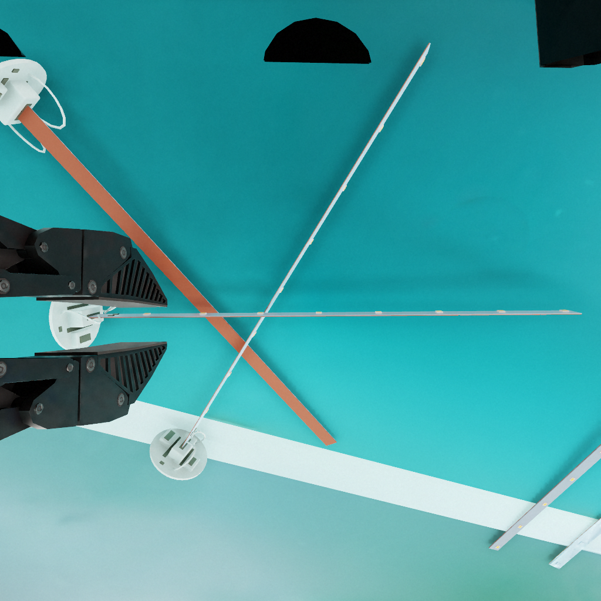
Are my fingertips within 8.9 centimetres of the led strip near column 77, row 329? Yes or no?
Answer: Yes
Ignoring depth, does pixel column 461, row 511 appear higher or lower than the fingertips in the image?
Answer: Lower
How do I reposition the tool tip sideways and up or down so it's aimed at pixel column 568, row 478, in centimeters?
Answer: right: 30; down: 12
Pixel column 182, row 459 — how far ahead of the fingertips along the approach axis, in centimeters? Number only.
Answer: 5
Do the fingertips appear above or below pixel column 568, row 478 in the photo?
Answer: Above
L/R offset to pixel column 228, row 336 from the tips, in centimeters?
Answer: right: 4
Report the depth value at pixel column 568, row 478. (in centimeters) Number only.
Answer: 27
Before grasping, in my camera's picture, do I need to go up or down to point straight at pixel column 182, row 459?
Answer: down
